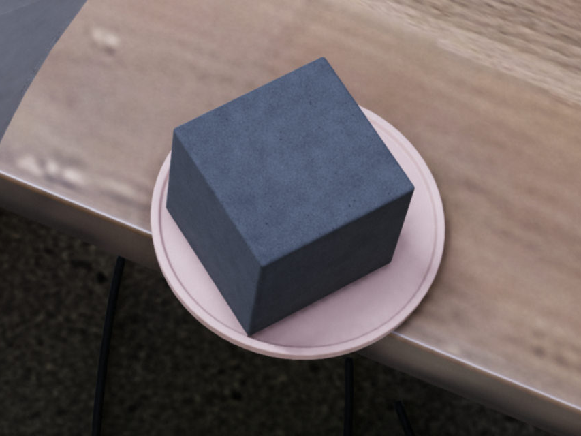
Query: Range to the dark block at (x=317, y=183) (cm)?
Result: The camera is 64.0 centimeters from the dark block at (x=317, y=183).
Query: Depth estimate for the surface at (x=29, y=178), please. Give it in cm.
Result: Estimated at 69.6 centimeters.
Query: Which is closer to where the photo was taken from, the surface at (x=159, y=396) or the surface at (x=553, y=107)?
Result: Should be the surface at (x=553, y=107).
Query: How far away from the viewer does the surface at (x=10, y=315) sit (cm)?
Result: It's 160.4 centimeters away.
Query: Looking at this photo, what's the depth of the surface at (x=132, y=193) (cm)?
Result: It's about 69.8 centimeters away.
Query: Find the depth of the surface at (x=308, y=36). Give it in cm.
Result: I'd estimate 73.1 centimeters.
